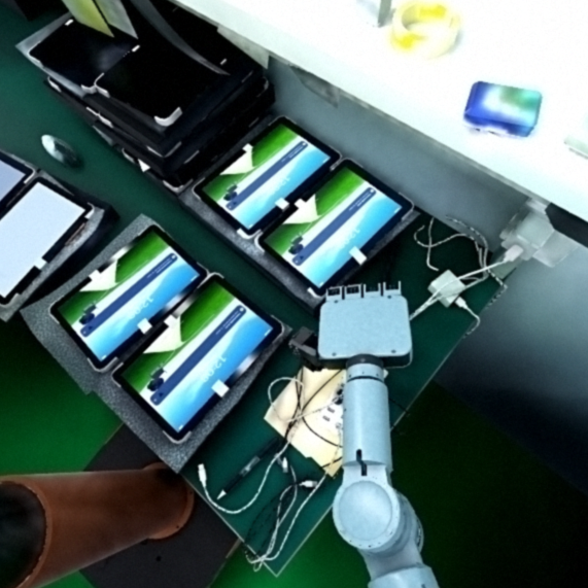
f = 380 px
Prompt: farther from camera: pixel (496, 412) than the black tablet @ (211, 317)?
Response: Yes

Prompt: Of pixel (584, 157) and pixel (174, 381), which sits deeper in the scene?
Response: Comparing pixel (174, 381) and pixel (584, 157), the more distant object is pixel (174, 381).

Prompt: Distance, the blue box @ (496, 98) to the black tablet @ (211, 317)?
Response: The blue box @ (496, 98) and the black tablet @ (211, 317) sit about 47.1 cm from each other.

